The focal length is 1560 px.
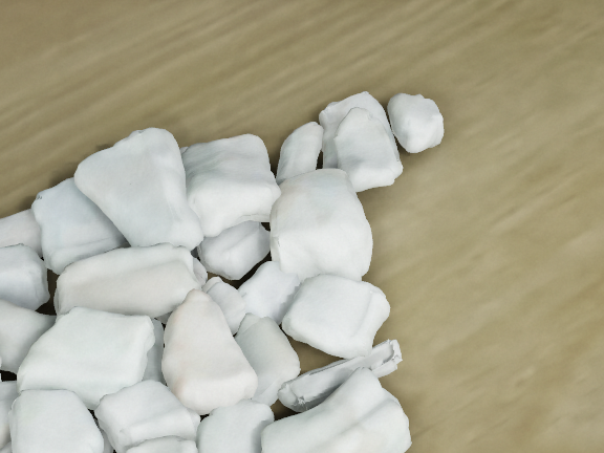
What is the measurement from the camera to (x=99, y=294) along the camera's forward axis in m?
0.326

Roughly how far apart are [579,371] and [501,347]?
17mm

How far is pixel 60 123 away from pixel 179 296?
0.081 meters

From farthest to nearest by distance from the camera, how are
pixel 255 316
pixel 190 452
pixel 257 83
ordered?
pixel 257 83 > pixel 255 316 > pixel 190 452

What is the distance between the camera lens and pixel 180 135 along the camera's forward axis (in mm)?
379

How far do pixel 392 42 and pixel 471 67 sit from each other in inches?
0.89

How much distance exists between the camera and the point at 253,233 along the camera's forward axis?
0.343 meters

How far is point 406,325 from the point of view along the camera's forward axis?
330 millimetres

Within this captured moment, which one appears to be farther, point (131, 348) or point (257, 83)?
point (257, 83)

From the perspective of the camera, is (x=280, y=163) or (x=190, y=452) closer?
(x=190, y=452)

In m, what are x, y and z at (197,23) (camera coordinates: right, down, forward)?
(-0.027, -0.053, 0.407)

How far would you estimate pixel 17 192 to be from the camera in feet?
1.226

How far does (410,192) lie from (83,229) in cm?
7.4

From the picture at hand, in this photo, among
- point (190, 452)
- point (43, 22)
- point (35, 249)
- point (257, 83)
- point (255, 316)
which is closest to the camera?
point (190, 452)

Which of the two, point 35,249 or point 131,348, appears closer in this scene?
point 131,348

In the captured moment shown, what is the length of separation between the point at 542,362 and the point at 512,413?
0.014 m

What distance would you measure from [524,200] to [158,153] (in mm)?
82

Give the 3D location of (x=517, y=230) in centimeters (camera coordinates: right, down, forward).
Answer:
(4.8, 0.1, 34.4)

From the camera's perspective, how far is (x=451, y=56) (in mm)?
385

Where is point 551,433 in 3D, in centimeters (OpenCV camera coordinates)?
(4.9, 4.1, 30.7)

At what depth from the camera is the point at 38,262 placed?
1.129 ft

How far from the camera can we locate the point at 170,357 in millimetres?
317

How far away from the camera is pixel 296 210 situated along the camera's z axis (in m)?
0.334
